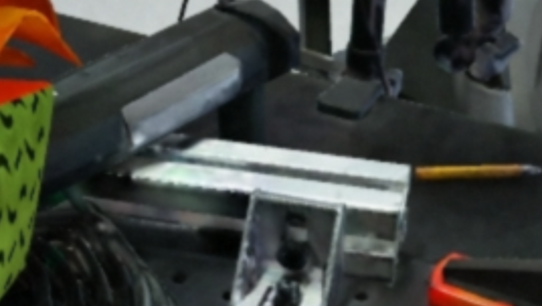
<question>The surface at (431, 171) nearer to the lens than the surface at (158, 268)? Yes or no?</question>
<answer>no</answer>
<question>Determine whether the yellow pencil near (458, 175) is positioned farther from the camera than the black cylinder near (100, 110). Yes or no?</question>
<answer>yes</answer>
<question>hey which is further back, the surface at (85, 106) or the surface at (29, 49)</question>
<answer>surface at (29, 49)</answer>
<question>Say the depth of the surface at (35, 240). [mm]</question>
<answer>370</answer>
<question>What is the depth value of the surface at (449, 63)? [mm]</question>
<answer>594</answer>
